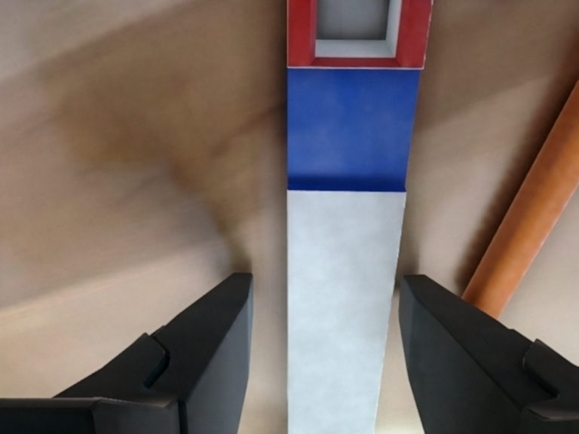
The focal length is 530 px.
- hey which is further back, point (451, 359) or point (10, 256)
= point (10, 256)
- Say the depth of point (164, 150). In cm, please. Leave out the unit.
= 9.7
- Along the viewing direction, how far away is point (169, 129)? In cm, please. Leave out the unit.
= 9.4
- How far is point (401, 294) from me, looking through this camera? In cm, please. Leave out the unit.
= 10.8
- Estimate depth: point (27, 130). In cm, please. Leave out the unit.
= 9.5
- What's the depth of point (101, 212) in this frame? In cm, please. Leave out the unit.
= 10.4
